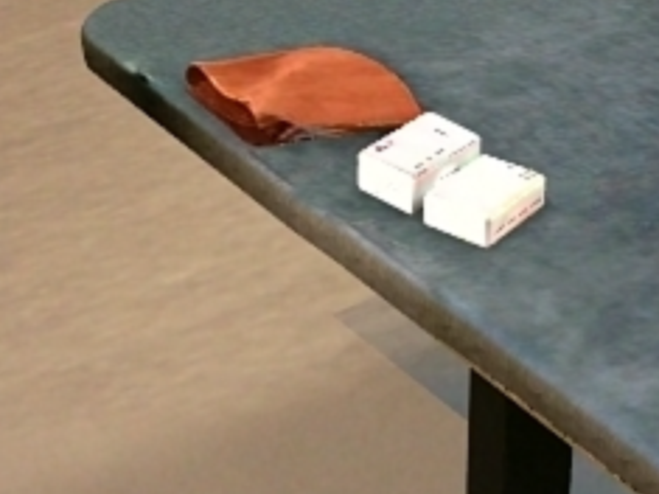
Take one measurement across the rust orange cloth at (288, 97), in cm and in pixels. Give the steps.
Real size ≈ 14.6 cm
Opposite edges: (205, 108), (403, 82)
Apparent size = √((403 - 205)² + (108 - 82)²) = 200 px
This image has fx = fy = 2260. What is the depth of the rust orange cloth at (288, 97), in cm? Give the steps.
Distance from the camera = focal length × real size / apparent size = 2260 × 14.6 / 200 = 165.0 cm
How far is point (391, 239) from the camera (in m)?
1.489
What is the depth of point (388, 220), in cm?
151.2
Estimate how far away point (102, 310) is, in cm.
275.6
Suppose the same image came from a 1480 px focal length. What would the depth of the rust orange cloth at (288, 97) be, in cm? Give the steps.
Distance from the camera = focal length × real size / apparent size = 1480 × 14.6 / 200 = 108.0 cm
